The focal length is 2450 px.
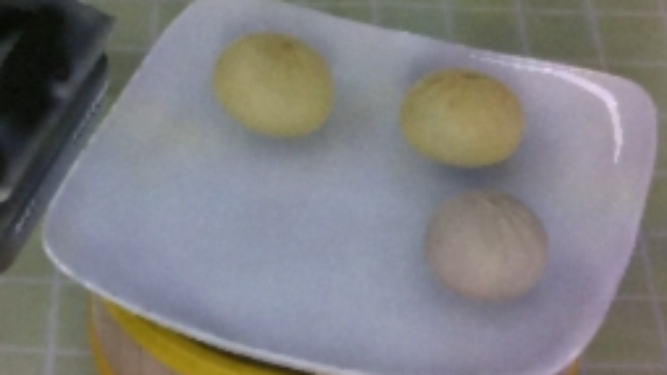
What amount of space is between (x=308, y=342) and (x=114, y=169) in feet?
0.435

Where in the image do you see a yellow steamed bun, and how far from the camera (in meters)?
[256, 95], 1.074 meters

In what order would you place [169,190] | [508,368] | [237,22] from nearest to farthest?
[508,368] < [169,190] < [237,22]

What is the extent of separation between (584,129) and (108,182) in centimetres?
21.8

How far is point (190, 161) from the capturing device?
3.541ft

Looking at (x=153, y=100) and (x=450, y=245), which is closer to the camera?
(x=450, y=245)

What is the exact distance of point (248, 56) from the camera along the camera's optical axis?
1.080 metres

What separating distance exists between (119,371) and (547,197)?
202mm

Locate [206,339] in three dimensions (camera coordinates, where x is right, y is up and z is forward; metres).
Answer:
(-0.050, -0.060, 0.968)

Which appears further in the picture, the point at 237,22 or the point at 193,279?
the point at 237,22

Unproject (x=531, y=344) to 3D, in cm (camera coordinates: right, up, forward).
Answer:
(8.0, -6.4, 99.4)

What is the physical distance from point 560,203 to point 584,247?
32 mm

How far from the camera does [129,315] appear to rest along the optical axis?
1.006 metres

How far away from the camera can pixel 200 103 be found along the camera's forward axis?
111.3cm

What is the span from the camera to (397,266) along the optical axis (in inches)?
40.61

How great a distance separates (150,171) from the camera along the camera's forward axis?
1071 mm

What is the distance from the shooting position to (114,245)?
1.026 metres

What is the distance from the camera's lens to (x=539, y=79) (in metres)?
1.128
